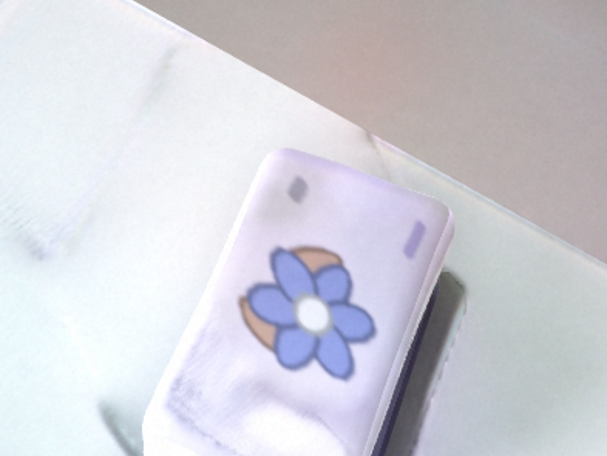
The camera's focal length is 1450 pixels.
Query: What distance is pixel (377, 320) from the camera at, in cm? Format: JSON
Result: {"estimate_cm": 43.3}
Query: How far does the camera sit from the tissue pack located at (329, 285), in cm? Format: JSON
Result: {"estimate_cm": 43.6}
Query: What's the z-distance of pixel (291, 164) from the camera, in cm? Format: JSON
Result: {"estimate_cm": 45.6}
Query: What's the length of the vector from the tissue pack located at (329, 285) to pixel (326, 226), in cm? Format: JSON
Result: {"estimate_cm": 1.9}
